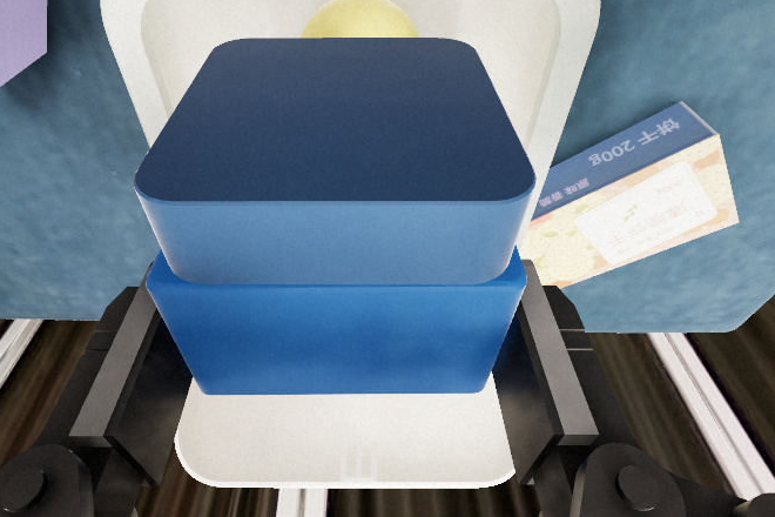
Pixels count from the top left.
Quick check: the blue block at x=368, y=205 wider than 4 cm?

yes

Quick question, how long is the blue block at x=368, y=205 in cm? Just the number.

8

